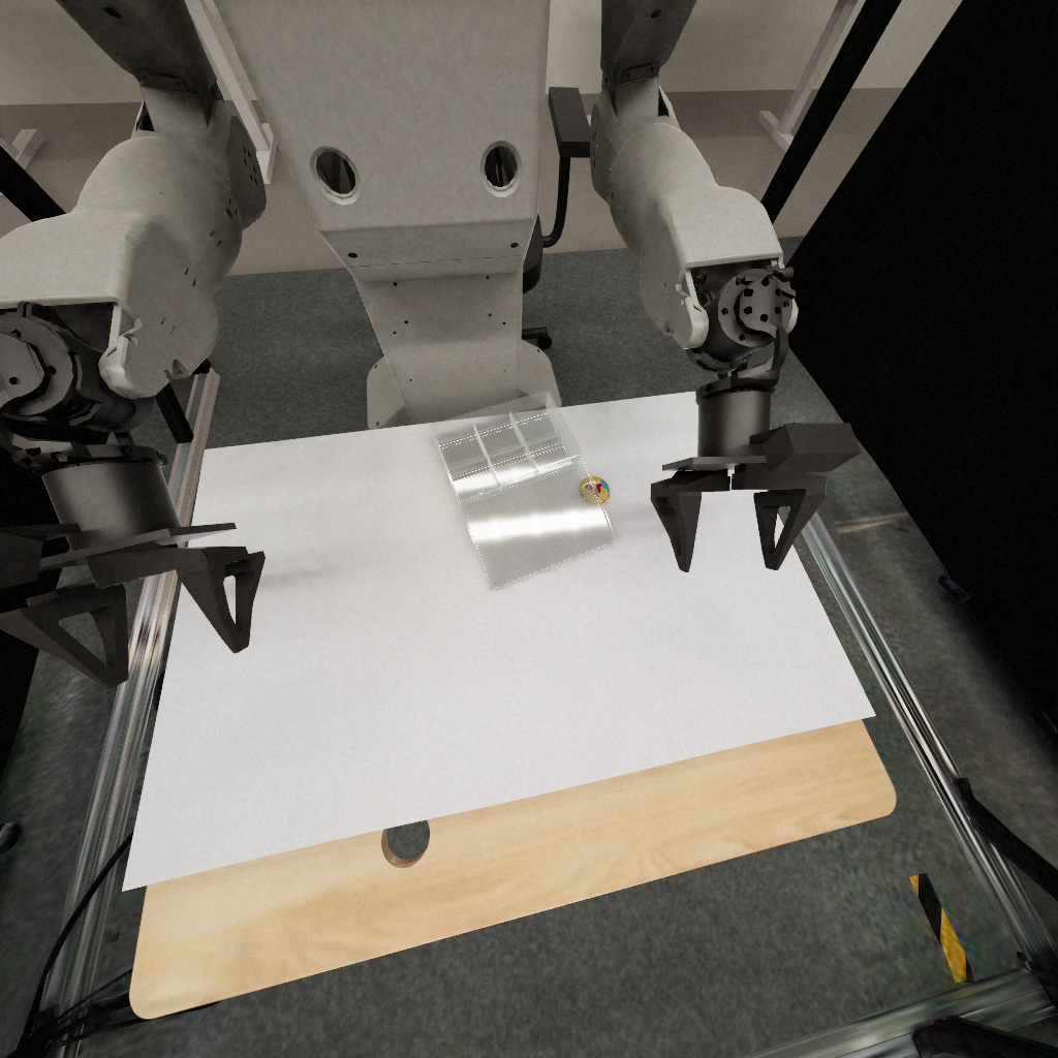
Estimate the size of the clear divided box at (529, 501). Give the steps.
Real size ~ 25.2 cm
Edges: (493, 405), (555, 569)
Apparent size = sqrt((555 - 493)**2 + (569 - 405)**2) = 175 px
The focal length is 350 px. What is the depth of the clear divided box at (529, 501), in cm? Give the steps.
Depth = focal length * real size / apparent size = 350 * 25.2 / 175 = 50.4 cm
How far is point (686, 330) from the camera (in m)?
0.31
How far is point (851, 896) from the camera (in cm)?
82.9
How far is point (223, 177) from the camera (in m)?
0.40
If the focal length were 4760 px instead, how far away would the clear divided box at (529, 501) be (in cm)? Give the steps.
Depth = focal length * real size / apparent size = 4760 * 25.2 / 175 = 685.4 cm
